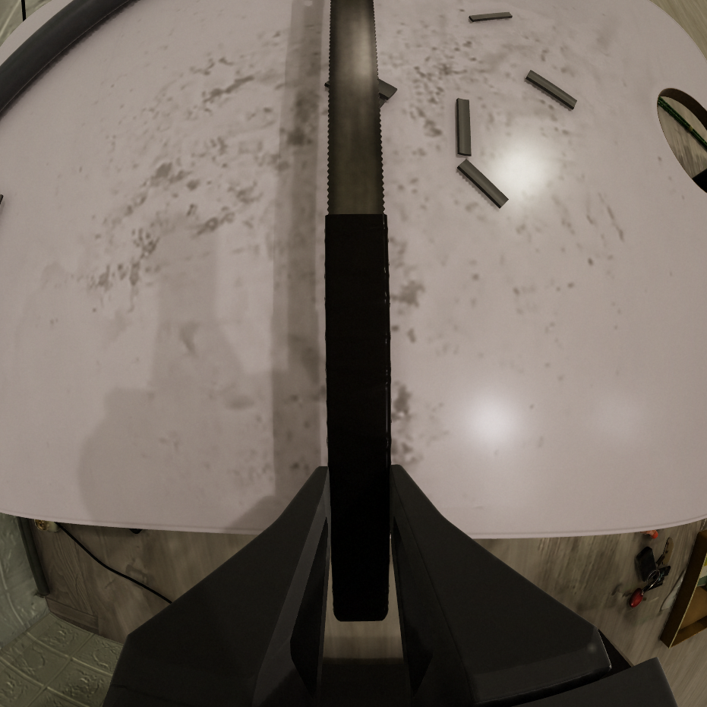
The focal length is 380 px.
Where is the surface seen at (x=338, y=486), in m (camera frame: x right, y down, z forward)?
(-0.004, 0.038, 0.106)

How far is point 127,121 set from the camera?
0.15 m

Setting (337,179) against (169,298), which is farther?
(169,298)

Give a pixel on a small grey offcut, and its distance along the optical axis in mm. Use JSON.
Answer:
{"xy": [466, 149], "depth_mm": 148}

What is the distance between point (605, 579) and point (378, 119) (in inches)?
25.03

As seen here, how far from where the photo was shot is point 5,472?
0.15 metres

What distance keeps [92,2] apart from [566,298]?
32.5cm

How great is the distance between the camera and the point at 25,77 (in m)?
0.14

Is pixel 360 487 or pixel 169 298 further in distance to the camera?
pixel 169 298

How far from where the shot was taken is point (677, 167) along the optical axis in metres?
0.15

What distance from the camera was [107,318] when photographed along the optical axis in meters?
0.15

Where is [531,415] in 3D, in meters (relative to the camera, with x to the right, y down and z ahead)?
(0.077, 0.027, 0.153)

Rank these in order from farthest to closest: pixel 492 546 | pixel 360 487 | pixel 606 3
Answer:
pixel 492 546 → pixel 606 3 → pixel 360 487

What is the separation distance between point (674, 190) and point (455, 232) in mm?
147

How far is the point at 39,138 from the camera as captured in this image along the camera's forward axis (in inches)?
5.89

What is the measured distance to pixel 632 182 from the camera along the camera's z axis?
0.15 m

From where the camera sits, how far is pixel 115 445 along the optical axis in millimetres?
153
